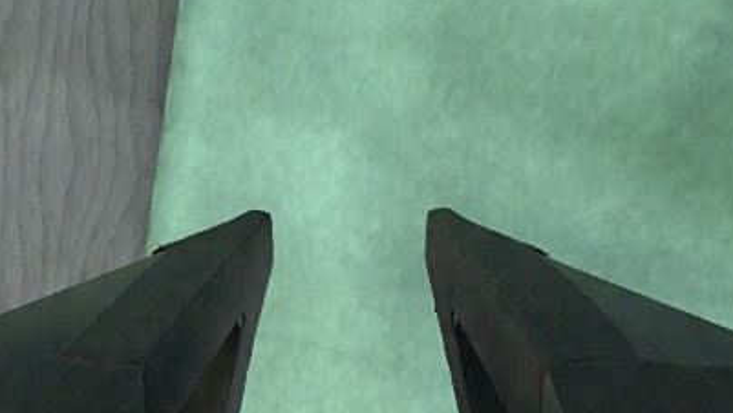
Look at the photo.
**Question:** Compute the depth of pixel column 677, row 285 in camera coordinates. (Unit: m) Return JSON.
**Answer:** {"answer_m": 0.187}

**Question:** Compute the depth of pixel column 704, row 406 in camera coordinates. (Unit: m) Return JSON.
**Answer:** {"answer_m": 0.084}

**Question:** How far does pixel column 13, row 119 lie from the point of view of this shot (m)? Return JSON.
**Answer:** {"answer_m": 0.187}

**Question:** Checking: how far is pixel column 295, row 35 from my camera right now (m)? Return JSON.
**Answer:** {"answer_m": 0.172}

**Question:** Camera distance of pixel column 353, row 293 (m)? Return JSON.
**Answer:** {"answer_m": 0.192}

